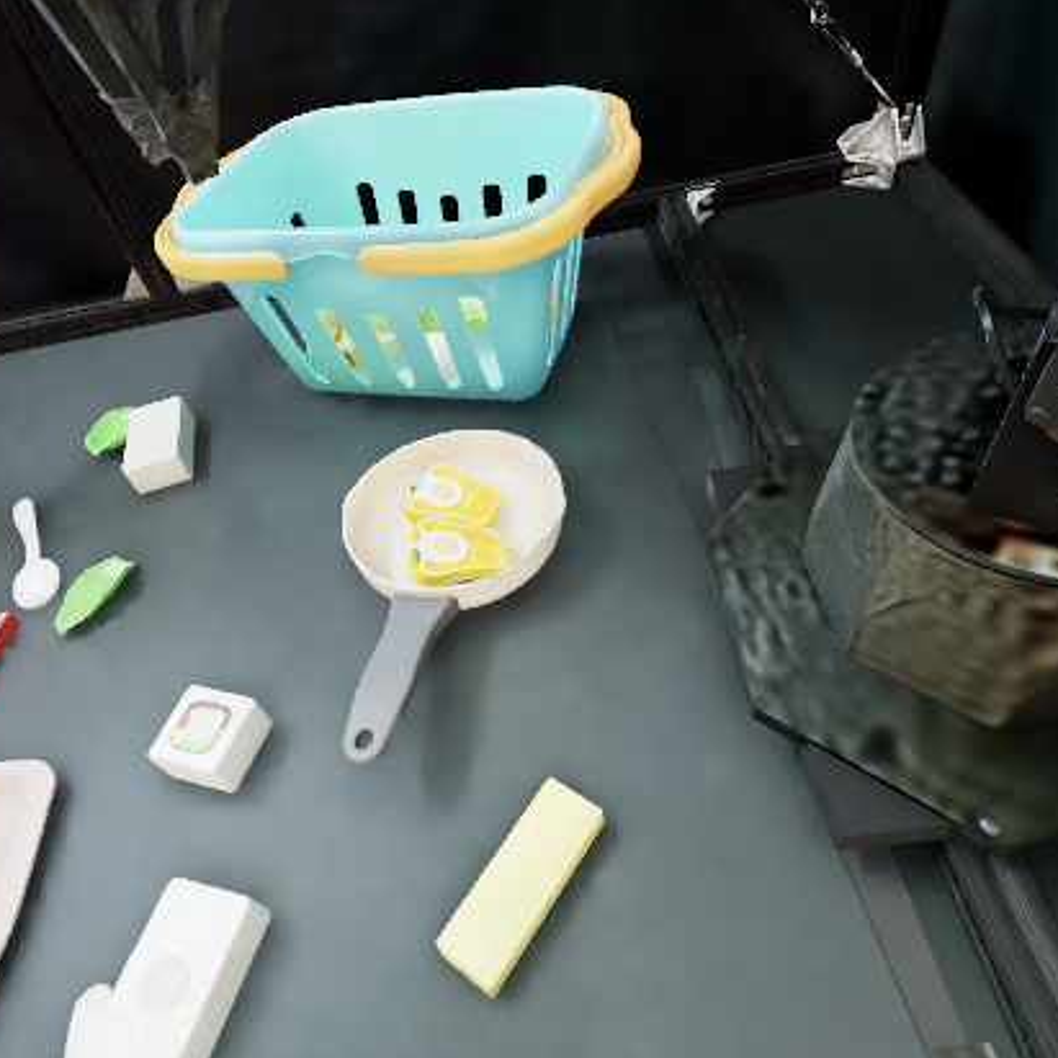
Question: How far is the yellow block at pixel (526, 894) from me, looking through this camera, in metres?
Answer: about 0.259 metres

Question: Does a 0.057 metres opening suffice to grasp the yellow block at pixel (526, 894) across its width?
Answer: yep

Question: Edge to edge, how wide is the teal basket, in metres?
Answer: about 0.249 metres

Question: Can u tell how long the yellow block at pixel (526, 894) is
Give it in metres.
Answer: about 0.076 metres

